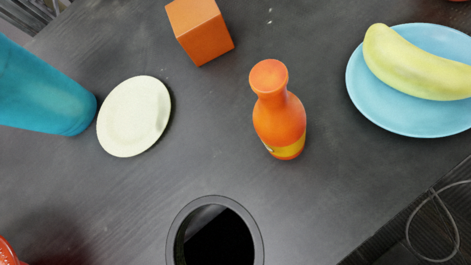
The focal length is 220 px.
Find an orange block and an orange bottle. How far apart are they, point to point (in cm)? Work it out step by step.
Orange block: pixel (201, 35), depth ~ 20.6 cm
Orange bottle: pixel (291, 123), depth ~ 11.7 cm
Gap in the image plane ~ 10.8 cm
Depth gap = 20.6 - 11.7 = 8.9 cm
Total distance = sqrt(gap in the image plane**2 + depth gap**2) = sqrt(10.8**2 + 8.9**2) = 14.0 cm
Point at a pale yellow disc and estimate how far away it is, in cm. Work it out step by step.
Pixel: (126, 111)
Opposite edges: (102, 147), (164, 85)
Span in pixels = sqrt((164 - 102)**2 + (147 - 85)**2) = 88 px
Actual span ~ 9.6 cm
Distance from the camera = focal length * actual span / span in pixels = 220 * 9.6 / 88 = 24.0 cm
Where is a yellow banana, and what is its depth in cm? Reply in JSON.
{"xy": [402, 74], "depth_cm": 15.2}
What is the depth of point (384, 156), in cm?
16.6
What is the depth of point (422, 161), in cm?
15.9
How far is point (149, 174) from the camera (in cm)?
22.0
